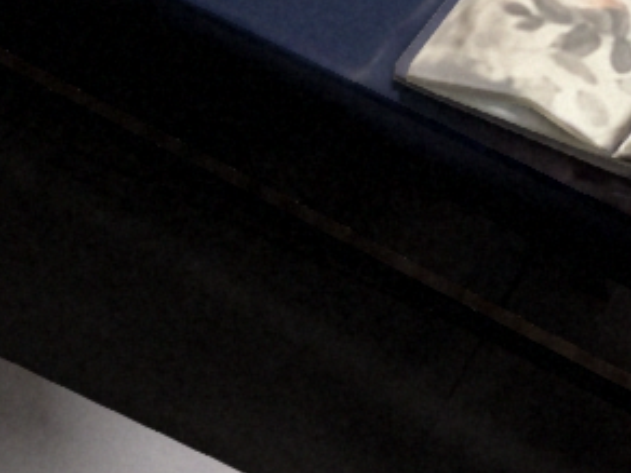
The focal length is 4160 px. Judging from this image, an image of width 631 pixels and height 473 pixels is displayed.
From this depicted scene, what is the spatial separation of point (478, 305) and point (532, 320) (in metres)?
0.091

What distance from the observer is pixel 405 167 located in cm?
466.2

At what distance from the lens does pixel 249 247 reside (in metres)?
4.920

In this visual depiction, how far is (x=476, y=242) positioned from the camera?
4.885 m

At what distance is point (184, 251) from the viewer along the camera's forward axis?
4929 millimetres

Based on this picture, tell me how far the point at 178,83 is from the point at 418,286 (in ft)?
1.314

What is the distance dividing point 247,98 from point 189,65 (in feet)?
0.259

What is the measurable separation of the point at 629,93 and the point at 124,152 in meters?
0.839

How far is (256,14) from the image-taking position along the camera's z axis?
14.975 ft

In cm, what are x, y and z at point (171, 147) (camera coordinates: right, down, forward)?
(-17.0, -10.5, 491.3)

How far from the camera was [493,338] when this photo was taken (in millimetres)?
4811

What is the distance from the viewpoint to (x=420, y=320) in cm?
485.0

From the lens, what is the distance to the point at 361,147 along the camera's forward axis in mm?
4686

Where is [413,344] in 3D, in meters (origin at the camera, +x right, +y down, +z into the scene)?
(0.114, 0.126, 4.837)

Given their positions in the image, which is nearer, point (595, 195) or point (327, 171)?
point (595, 195)
